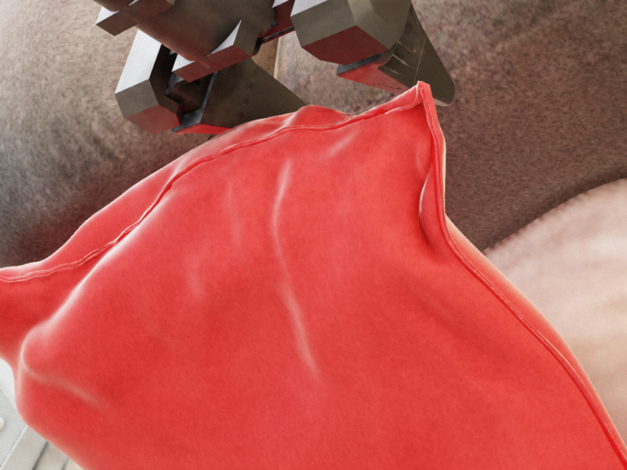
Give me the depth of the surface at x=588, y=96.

54.8cm.

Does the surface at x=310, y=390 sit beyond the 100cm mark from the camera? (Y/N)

N.

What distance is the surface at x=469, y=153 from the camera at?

59.9cm.

